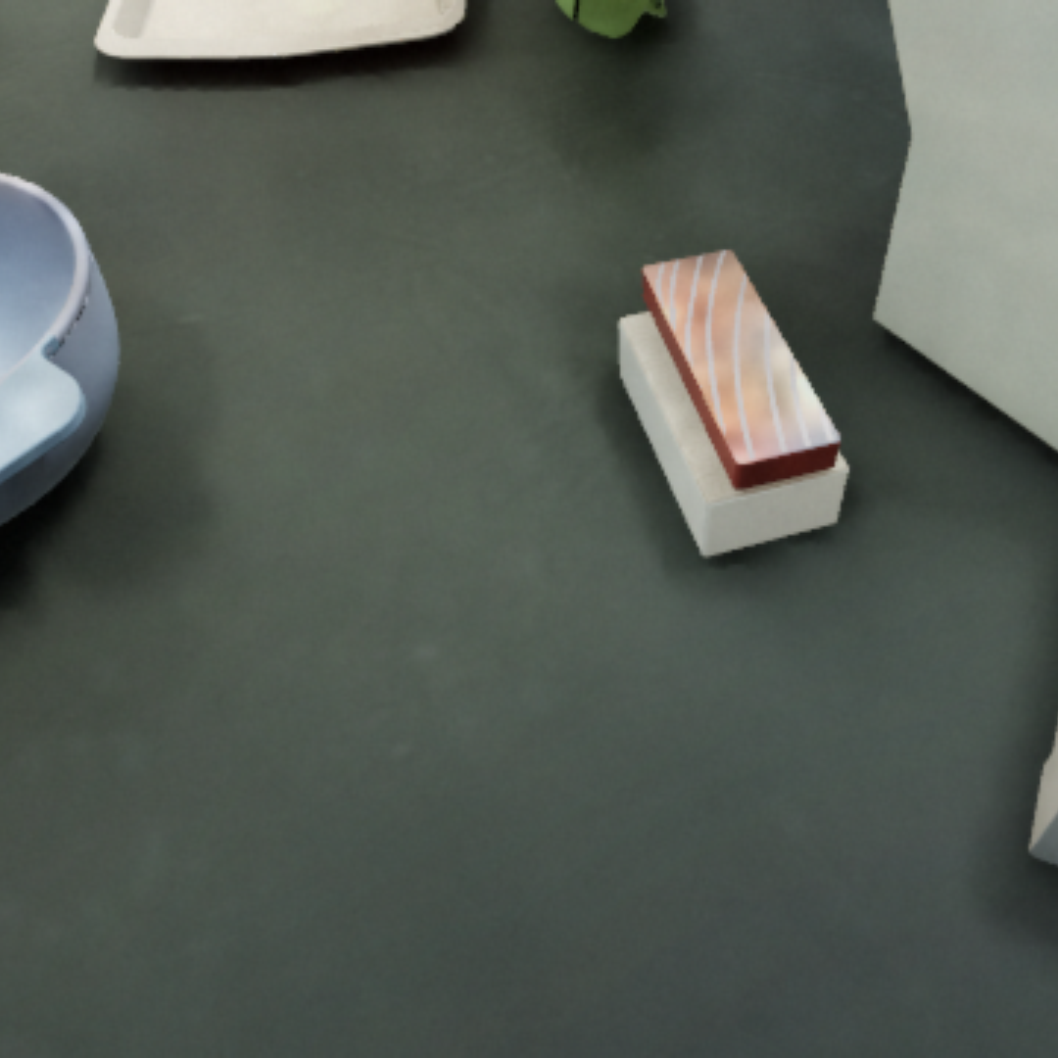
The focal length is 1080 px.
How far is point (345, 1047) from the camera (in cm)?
20.5
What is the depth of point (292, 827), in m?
0.233
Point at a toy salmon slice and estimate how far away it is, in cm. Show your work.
Position in the image: (756, 421)
Edge pixels: (688, 392), (786, 343)
Span in the image = sqrt((786 - 688)**2 + (392 - 343)**2) = 110 px
True span ~ 2.8 cm
Depth = focal length * true span / span in the image = 1080 * 2.8 / 110 = 27.5 cm
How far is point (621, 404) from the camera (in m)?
0.309
